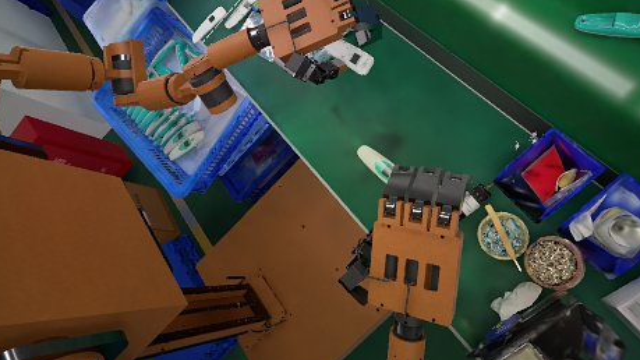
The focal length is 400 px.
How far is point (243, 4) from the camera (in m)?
1.141
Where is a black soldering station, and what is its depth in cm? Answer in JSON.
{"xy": [568, 331], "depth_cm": 56.7}
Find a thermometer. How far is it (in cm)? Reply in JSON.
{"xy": [165, 115], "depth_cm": 136.7}
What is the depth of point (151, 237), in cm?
70.4
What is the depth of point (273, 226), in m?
1.424
